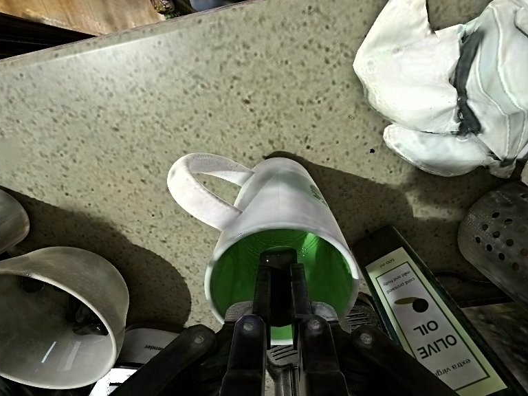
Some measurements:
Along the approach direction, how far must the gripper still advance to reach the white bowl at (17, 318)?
10.4 centimeters
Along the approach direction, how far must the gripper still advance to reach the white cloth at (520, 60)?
10.2 centimeters
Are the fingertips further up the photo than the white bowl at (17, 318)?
yes
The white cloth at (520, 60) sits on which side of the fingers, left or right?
right
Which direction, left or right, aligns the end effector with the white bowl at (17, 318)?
left
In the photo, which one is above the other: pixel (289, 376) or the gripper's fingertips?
the gripper's fingertips
